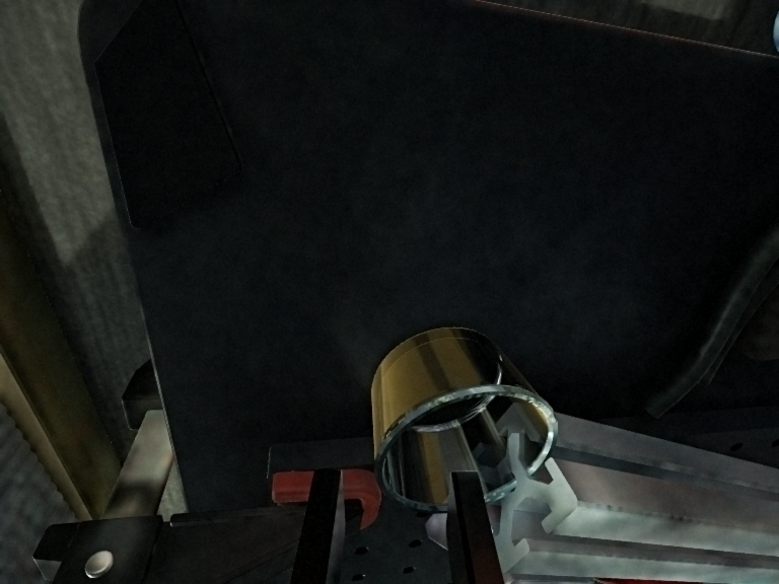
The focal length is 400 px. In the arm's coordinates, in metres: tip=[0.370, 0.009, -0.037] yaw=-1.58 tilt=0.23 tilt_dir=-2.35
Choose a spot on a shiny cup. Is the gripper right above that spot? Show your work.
Shiny cup: at (445, 384)
Spot straight below the gripper: (384, 442)
Error right in the image ≈ 0.017 m
Error up in the image ≈ 0.021 m
Image right, in the arm's axes = (cos(yaw), sin(yaw)) = (cos(-1.58), sin(-1.58)) = (-0.009, -1.000)
Image up, in the arm's axes = (-sin(yaw), cos(yaw)) = (1.000, -0.009)
Move = error right × image right + error up × image up = 0.017 × (-0.009, -1.000) + 0.021 × (1.000, -0.009) = (0.021, -0.017) m
New position = tip + move = (0.370, 0.009) + (0.021, -0.017) = (0.391, -0.008) m
Distance to move = √(0.021² + (-0.017)²) = 0.027 m
Lined up (within 0.02 m)? 0.027 ≥ 0.02, so no
